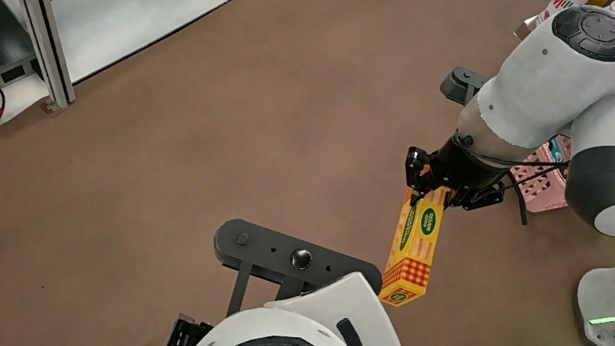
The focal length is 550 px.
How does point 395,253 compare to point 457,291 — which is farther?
point 457,291

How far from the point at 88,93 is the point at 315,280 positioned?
831 millimetres

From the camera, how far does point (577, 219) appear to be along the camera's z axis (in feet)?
3.849

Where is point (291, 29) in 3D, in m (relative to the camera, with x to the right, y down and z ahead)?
(-0.035, -0.321, 1.228)

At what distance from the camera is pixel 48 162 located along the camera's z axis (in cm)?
97.4

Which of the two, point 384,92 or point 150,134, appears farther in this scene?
point 384,92

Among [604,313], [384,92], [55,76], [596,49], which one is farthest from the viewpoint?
[384,92]

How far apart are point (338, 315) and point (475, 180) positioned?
367 millimetres

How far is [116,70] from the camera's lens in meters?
1.085

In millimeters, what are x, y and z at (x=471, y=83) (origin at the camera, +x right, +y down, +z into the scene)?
(198, -108, 664)

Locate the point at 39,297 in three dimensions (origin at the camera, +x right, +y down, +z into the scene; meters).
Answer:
(-0.427, 0.199, 0.876)

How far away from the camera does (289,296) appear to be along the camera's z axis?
369mm

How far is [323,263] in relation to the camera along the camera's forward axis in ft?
1.237

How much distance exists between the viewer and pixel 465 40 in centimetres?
133.1

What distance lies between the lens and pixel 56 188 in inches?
37.70

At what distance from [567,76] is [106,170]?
78.5 centimetres

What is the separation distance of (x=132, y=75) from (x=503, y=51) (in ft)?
2.854

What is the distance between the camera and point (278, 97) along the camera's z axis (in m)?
1.141

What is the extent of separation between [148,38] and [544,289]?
944 millimetres

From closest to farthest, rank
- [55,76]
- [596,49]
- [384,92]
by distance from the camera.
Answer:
[596,49], [55,76], [384,92]

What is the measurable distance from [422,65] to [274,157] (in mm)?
438

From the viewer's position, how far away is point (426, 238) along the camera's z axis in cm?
72.8
